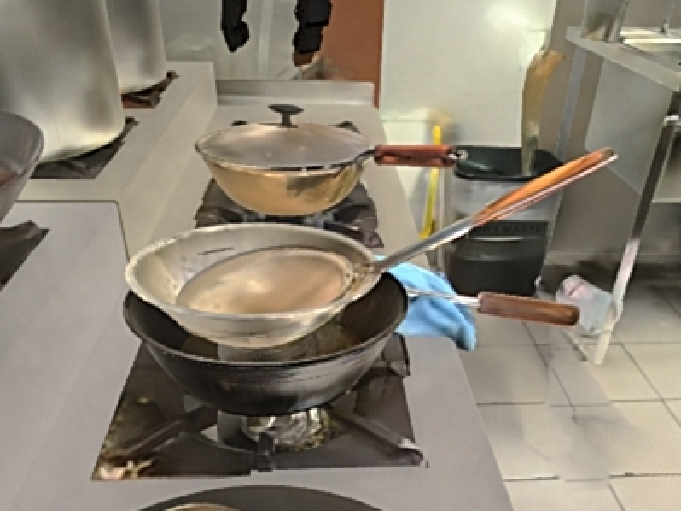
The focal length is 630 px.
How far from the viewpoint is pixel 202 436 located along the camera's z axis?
23.78 inches

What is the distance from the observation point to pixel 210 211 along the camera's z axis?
108.6cm

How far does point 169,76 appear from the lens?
1.502 m

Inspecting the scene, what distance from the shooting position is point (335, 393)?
1.883ft

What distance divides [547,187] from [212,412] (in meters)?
0.384

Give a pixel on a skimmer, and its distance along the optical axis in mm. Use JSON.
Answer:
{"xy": [296, 277], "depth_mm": 701}

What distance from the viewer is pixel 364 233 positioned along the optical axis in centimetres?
97.5

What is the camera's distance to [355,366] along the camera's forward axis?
55.6 centimetres

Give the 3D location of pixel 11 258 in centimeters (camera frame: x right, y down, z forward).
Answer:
(-34.7, 1.2, 67.8)

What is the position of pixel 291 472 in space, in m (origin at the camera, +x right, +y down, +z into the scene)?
(-0.044, 0.197, 0.537)

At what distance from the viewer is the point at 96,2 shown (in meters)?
0.955

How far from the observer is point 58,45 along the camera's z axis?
89.2 cm

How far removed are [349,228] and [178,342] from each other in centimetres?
40.1
